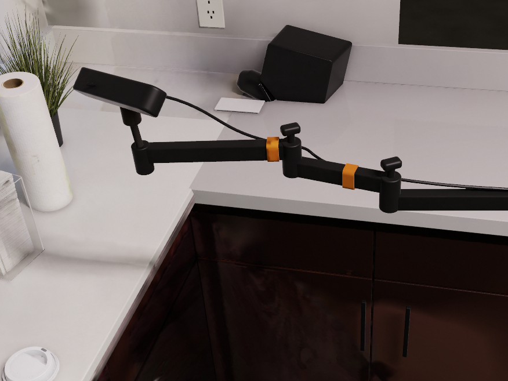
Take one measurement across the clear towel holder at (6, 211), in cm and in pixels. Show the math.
Actual size ≈ 19.4 cm
Edges: (15, 174), (15, 277)
Size in the image = 277 − 174 = 103 px
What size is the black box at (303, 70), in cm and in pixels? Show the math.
Actual size ≈ 18.1 cm
Edges: (296, 101), (313, 31)
Size in the image = √((313 − 296)² + (101 − 31)²) = 72 px
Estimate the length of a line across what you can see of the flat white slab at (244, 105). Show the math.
Actual size ≈ 11.6 cm
Edges: (217, 103), (262, 107)
Size in the image = √((262 − 217)² + (107 − 103)²) = 45 px
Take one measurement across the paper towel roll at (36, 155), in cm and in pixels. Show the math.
Actual size ≈ 29.5 cm
Edges: (9, 72), (55, 211)
Size in the image = √((55 − 9)² + (211 − 72)²) = 146 px
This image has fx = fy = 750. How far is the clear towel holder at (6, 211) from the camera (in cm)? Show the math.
Depth = focal length × actual size / size in the image = 750 × 19.4 / 103 = 141.3 cm
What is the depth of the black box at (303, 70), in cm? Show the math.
Depth = focal length × actual size / size in the image = 750 × 18.1 / 72 = 188.5 cm
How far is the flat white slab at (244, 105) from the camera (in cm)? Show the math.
Depth = focal length × actual size / size in the image = 750 × 11.6 / 45 = 193.3 cm
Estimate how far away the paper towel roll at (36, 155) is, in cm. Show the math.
Depth = focal length × actual size / size in the image = 750 × 29.5 / 146 = 151.5 cm
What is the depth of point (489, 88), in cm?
189.7
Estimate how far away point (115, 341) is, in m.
1.31
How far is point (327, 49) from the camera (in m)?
1.85
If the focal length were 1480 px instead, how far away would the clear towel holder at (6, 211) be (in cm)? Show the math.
Depth = focal length × actual size / size in the image = 1480 × 19.4 / 103 = 278.8 cm
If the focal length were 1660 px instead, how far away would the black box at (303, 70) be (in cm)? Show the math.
Depth = focal length × actual size / size in the image = 1660 × 18.1 / 72 = 417.3 cm
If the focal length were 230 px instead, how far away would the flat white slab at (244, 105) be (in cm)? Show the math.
Depth = focal length × actual size / size in the image = 230 × 11.6 / 45 = 59.3 cm
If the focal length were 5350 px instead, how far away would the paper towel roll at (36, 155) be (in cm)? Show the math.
Depth = focal length × actual size / size in the image = 5350 × 29.5 / 146 = 1081.0 cm
